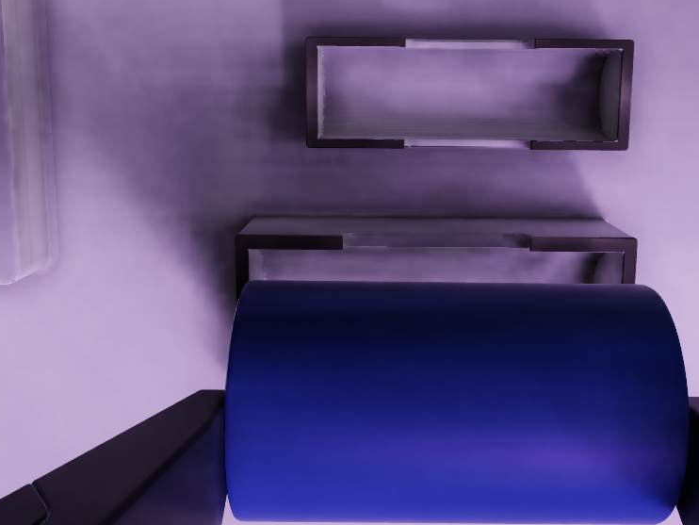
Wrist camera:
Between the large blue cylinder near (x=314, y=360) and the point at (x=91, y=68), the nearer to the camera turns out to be the large blue cylinder near (x=314, y=360).
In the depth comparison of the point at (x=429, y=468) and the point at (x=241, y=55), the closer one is the point at (x=429, y=468).
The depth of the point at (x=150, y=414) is 0.16m.
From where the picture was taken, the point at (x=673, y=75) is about 0.15m away.
